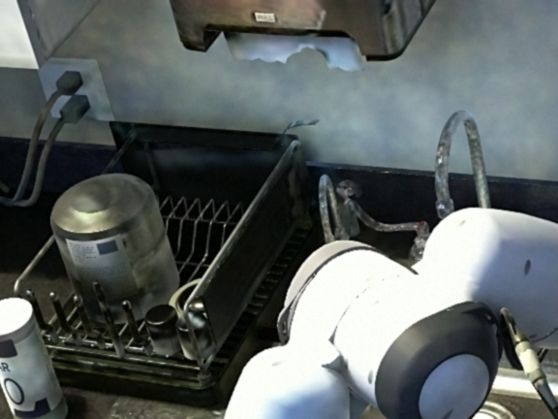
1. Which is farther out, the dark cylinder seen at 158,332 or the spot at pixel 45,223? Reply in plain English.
The farther one is the spot at pixel 45,223.
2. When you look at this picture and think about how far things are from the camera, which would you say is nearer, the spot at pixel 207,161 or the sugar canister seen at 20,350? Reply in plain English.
Closer: the sugar canister seen at 20,350
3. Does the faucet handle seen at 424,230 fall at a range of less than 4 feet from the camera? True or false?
false
